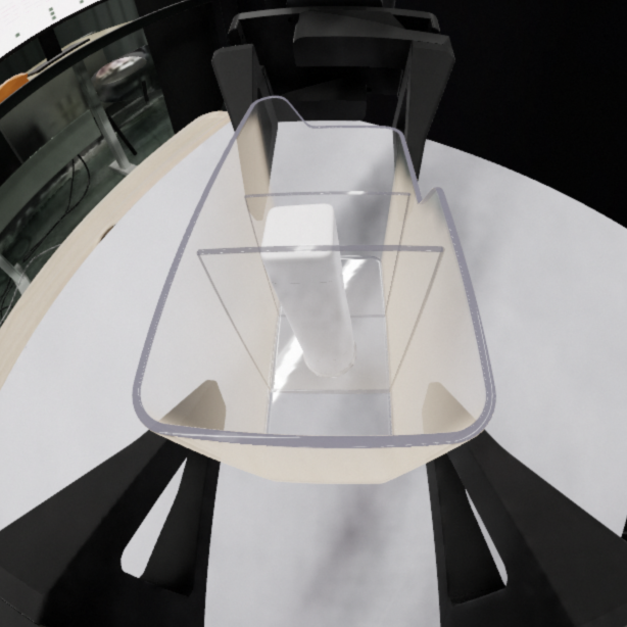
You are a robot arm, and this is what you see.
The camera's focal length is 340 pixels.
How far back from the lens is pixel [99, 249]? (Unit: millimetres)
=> Approx. 276 millimetres.
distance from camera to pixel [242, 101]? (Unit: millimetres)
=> Approx. 119 millimetres.
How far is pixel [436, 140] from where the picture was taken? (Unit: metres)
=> Approx. 0.997 metres.
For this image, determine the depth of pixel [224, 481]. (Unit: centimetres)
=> Approx. 17.6 centimetres.
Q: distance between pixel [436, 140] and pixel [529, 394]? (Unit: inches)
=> Approx. 42.6 inches.
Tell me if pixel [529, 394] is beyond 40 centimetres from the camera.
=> No.
